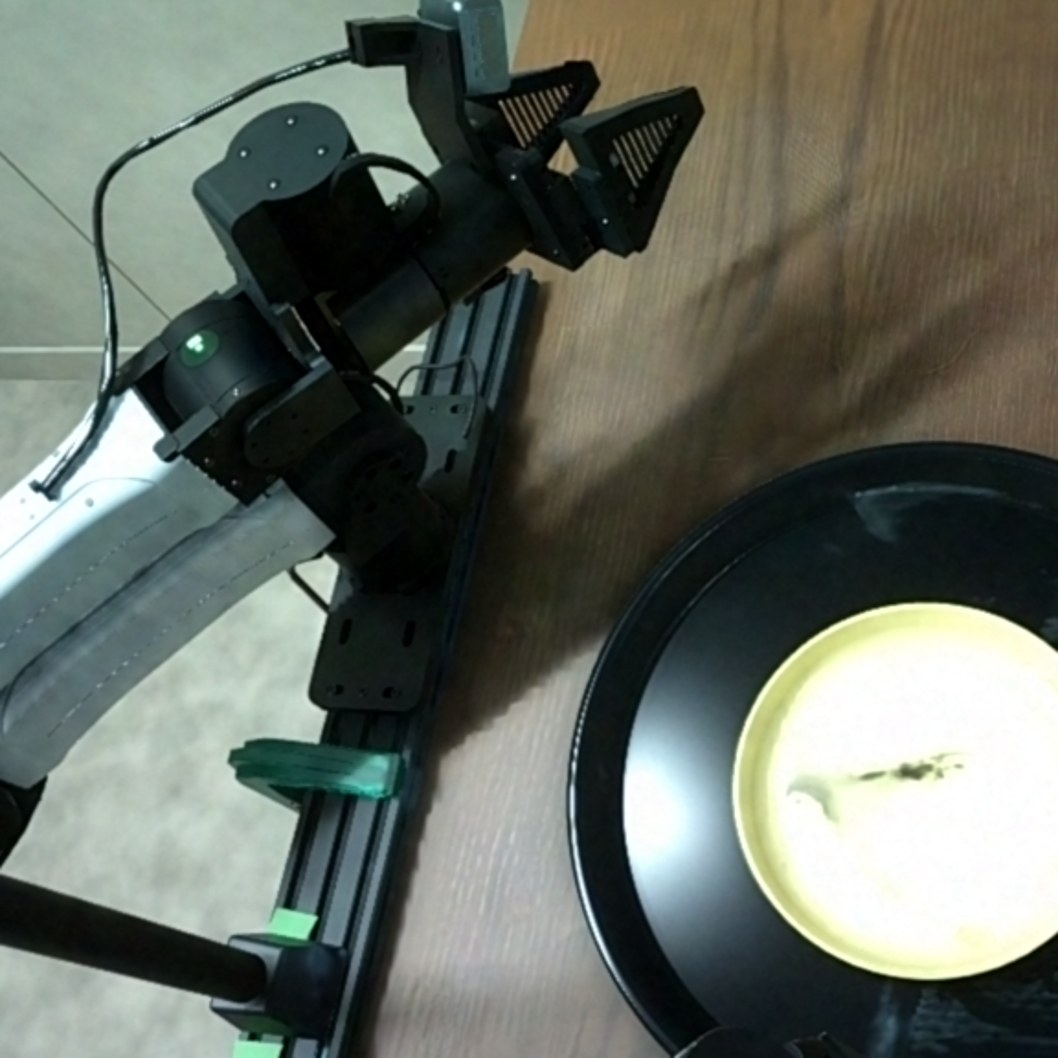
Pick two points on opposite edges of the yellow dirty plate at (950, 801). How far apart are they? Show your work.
True size: about 18.5 cm
Edges: (928, 604), (928, 979)
Size in the image = 979 - 604 = 375 px
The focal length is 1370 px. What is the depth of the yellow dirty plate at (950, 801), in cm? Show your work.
Distance from the camera = focal length * true size / size in the image = 1370 * 18.5 / 375 = 67.6 cm
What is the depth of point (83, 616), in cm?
66.0
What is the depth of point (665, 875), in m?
0.703
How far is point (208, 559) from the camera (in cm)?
66.6
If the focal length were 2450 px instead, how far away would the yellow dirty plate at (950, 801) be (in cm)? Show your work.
Distance from the camera = focal length * true size / size in the image = 2450 * 18.5 / 375 = 120.9 cm
